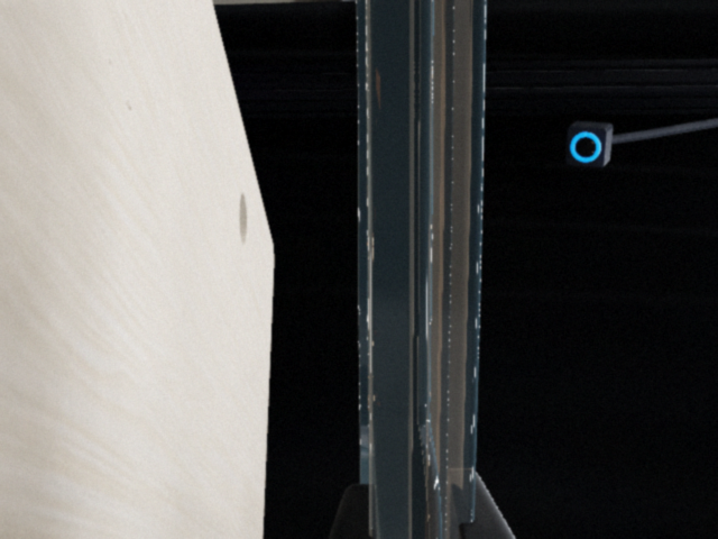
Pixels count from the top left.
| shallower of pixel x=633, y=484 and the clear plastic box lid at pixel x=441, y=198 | The clear plastic box lid at pixel x=441, y=198. |
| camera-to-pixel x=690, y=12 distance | 1.71 m. |
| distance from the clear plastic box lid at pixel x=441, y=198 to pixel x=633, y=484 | 1.68 m. |
